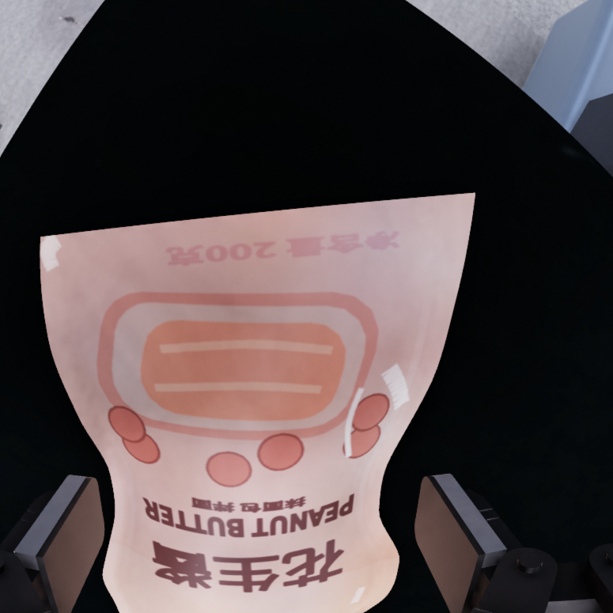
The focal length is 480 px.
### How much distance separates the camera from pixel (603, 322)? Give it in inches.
5.9 in.

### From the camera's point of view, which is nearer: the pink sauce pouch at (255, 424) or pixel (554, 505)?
The pink sauce pouch at (255, 424).

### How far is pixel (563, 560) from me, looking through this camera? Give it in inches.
6.8 in.

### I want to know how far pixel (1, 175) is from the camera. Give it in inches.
4.8 in.

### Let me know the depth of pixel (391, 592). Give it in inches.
6.4 in.

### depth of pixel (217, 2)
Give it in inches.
4.6 in.

